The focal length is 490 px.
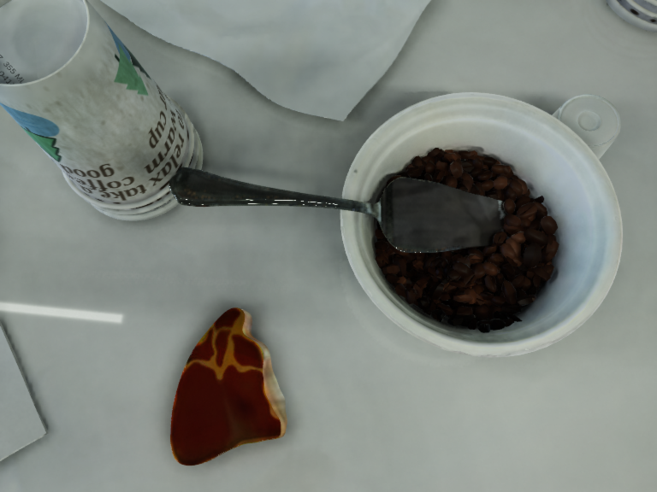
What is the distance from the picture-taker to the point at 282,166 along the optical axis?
34.8 cm

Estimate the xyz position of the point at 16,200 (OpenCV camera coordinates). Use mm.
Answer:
(-218, -32, 345)

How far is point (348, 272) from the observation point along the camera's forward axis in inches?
12.84

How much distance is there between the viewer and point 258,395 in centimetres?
29.3

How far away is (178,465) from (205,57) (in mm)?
286

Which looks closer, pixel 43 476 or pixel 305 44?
pixel 43 476

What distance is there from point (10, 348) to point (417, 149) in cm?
28.7

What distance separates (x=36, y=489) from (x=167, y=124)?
0.230 meters

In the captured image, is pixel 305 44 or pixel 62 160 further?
pixel 305 44

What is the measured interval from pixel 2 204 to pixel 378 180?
262 mm

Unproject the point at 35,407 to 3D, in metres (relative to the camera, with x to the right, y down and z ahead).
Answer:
(-0.179, 0.099, 0.303)

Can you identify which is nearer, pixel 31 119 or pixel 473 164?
pixel 31 119

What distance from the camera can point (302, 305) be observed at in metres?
0.321

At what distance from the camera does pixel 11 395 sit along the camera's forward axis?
0.997ft

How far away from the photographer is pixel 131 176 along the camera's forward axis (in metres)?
0.291

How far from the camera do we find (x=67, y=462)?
0.297m

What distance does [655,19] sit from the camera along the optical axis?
36.4cm
